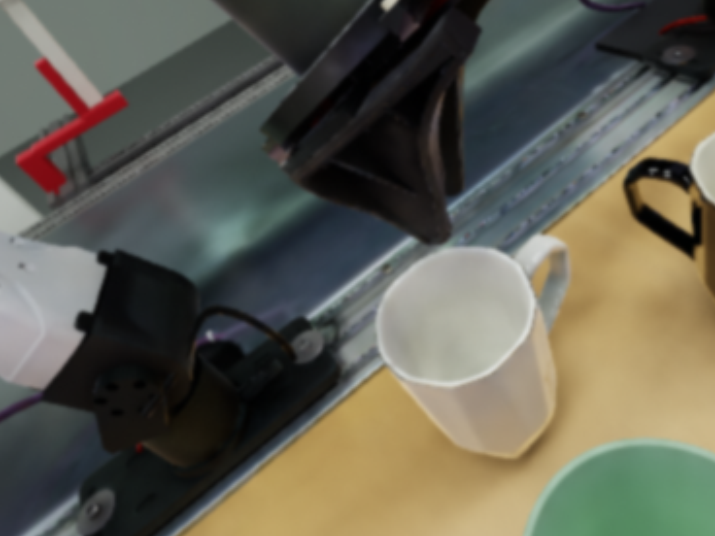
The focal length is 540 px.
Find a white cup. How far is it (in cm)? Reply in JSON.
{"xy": [492, 331], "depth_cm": 34.6}
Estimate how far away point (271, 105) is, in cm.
78.7
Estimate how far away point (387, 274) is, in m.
0.47
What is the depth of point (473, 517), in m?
0.31
